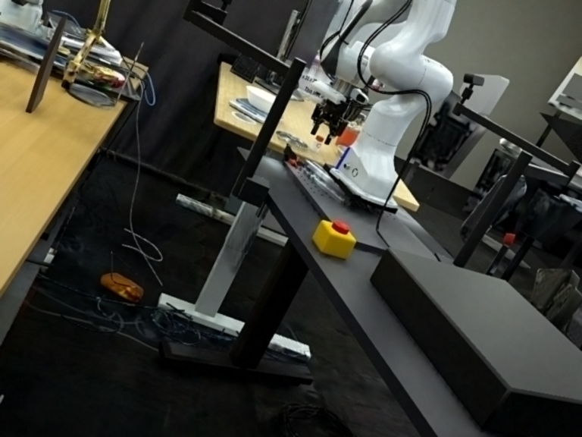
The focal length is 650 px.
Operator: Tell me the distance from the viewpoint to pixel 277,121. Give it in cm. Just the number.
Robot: 156
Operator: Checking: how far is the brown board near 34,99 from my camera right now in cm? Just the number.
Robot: 158
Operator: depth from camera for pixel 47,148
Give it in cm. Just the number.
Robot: 146
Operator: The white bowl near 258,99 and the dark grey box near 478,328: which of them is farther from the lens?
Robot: white bowl
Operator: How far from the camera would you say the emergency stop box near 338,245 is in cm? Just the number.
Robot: 143
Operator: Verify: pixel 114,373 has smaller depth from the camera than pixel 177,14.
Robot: Yes
